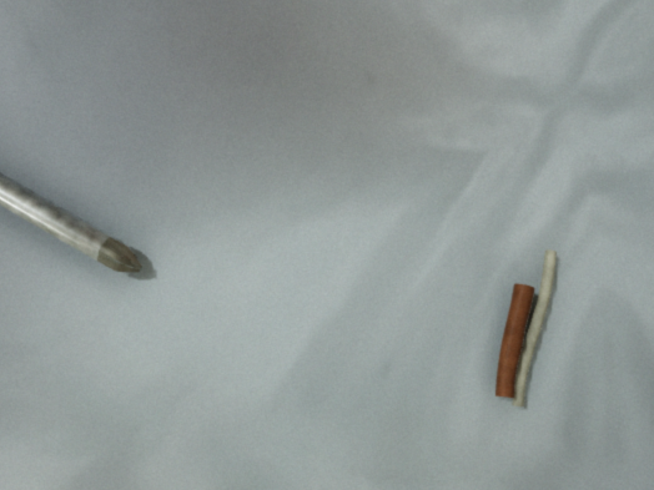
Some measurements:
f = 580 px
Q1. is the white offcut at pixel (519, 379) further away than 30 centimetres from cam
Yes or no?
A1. no

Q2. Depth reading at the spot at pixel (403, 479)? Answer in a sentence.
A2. The depth of the spot at pixel (403, 479) is 11.2 centimetres.

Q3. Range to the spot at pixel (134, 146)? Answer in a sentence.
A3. The distance from the camera to the spot at pixel (134, 146) is 11.9 centimetres.

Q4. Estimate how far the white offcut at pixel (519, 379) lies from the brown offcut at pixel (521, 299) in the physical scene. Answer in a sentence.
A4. Measured point to point, the brown offcut at pixel (521, 299) and the white offcut at pixel (519, 379) are 1.7 centimetres apart.

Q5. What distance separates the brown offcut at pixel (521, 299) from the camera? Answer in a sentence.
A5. The z-distance from the camera to the brown offcut at pixel (521, 299) is 11.3 centimetres.

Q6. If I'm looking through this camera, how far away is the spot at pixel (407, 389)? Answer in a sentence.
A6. From the lens, the spot at pixel (407, 389) is about 11.4 centimetres away.

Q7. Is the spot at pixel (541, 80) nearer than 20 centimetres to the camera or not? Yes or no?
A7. yes

